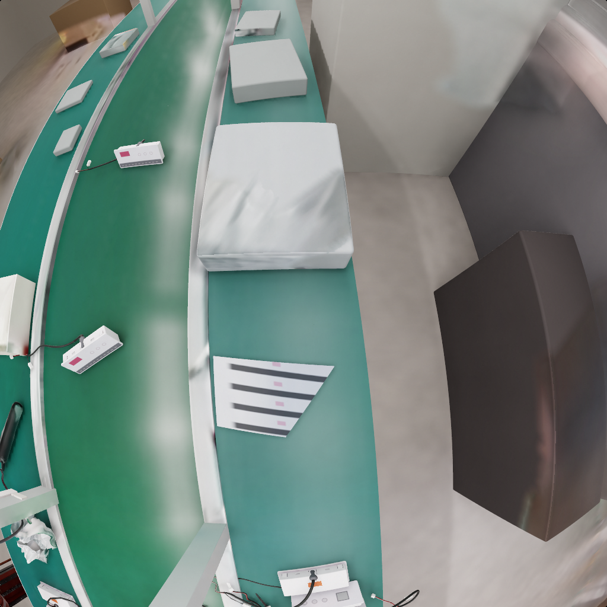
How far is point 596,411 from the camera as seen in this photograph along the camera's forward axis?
0.589 meters

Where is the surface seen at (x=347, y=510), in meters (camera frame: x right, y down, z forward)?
(0.083, 0.392, 0.460)

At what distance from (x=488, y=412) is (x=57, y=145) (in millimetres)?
1811

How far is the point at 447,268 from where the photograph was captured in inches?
56.36

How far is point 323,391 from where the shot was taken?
1.702ft

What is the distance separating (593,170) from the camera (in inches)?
23.39

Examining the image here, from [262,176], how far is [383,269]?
3.291ft

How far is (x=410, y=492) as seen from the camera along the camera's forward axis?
1.140 m

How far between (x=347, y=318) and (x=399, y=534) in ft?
4.194

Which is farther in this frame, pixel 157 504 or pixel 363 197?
pixel 363 197

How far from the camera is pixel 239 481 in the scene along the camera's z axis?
0.467 m

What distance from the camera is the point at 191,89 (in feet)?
2.416

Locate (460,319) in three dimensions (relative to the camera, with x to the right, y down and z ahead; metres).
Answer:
(0.676, 0.070, 1.146)

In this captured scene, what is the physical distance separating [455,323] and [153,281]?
1.180 m

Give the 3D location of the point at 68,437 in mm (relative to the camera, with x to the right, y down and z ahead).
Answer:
(-524, 298, 464)

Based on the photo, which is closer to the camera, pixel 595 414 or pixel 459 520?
pixel 595 414

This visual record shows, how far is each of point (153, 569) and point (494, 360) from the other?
3.968ft

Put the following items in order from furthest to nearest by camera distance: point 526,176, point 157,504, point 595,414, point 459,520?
point 459,520 > point 526,176 > point 595,414 > point 157,504

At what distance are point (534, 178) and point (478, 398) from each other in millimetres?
962

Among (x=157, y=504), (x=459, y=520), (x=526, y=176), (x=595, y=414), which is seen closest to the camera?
(x=157, y=504)

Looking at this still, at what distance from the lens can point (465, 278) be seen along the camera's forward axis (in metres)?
1.086

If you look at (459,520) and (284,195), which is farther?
(459,520)

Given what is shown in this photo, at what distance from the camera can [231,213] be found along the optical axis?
0.508m
